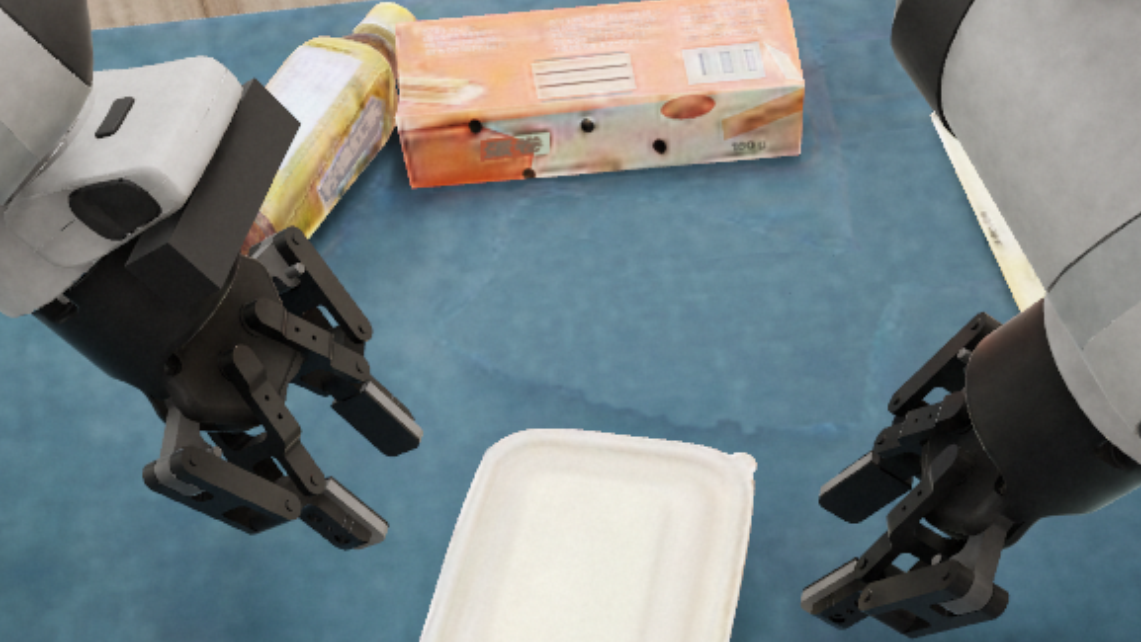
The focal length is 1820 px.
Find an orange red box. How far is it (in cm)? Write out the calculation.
Location: (647, 85)
Edges: (397, 106), (800, 70)
Size in the image = √((800 − 397)² + (106 − 70)²) = 405 px
True size ≈ 22.5 cm
Distance from the camera = focal length × true size / size in the image = 1820 × 22.5 / 405 = 101.1 cm
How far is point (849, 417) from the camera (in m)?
0.92
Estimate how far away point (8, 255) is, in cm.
65.2
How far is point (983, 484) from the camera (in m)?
0.66
